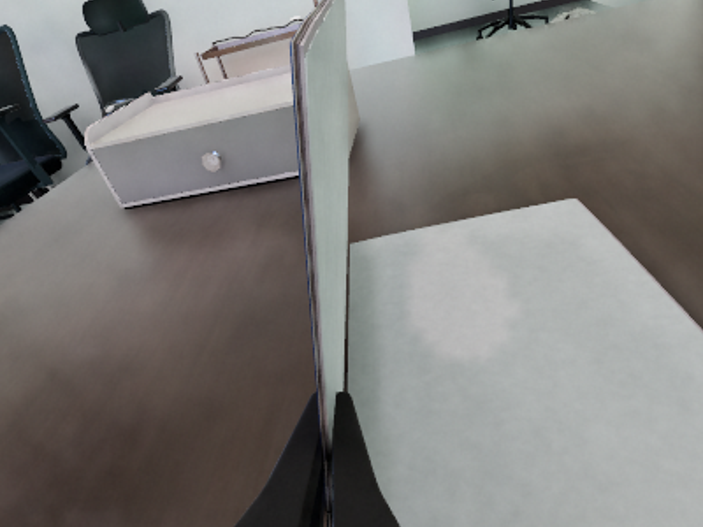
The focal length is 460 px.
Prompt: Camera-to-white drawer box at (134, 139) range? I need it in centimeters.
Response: 43.3 cm.

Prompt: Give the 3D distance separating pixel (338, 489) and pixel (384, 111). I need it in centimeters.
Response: 53.1 cm.

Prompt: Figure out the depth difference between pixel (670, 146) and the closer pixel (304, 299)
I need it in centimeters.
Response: 4.9 cm.

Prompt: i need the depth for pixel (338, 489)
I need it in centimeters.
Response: 7.7 cm.

